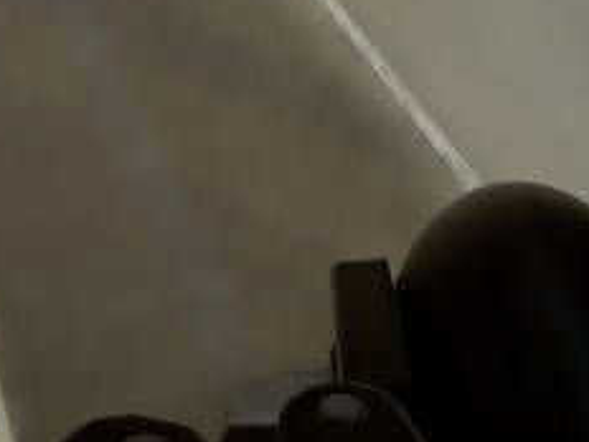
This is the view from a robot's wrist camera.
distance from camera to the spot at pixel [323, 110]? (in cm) 29.3 cm
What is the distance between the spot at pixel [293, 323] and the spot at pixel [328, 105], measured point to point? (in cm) 7.1 cm
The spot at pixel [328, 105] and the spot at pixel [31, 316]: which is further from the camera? the spot at pixel [328, 105]
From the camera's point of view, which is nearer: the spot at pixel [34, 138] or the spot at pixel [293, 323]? the spot at pixel [293, 323]
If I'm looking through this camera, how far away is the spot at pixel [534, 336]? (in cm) 13.9 cm
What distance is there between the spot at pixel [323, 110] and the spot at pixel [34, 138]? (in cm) 6.3 cm
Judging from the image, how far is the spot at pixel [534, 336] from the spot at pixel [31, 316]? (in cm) 12.6 cm
